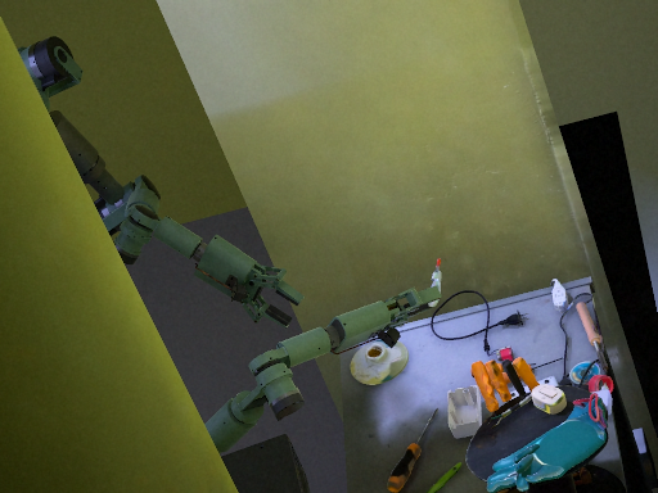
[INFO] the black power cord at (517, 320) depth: 4.49 m
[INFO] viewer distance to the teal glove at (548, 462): 3.91 m
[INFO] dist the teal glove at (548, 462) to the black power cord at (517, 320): 0.61 m
